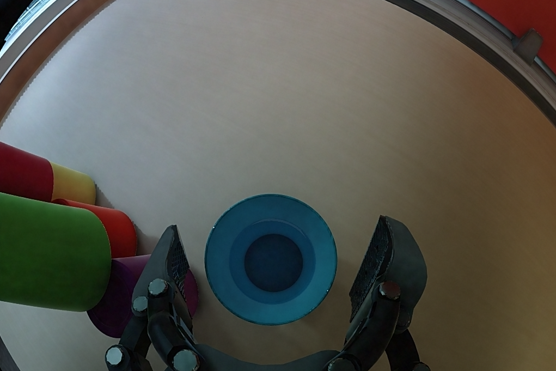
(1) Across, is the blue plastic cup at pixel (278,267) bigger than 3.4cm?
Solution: yes
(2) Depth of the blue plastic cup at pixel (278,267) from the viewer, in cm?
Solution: roughly 16.9cm
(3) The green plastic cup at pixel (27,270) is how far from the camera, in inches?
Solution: roughly 2.8in
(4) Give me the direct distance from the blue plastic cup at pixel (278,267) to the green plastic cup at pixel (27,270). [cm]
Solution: roughly 15.4cm
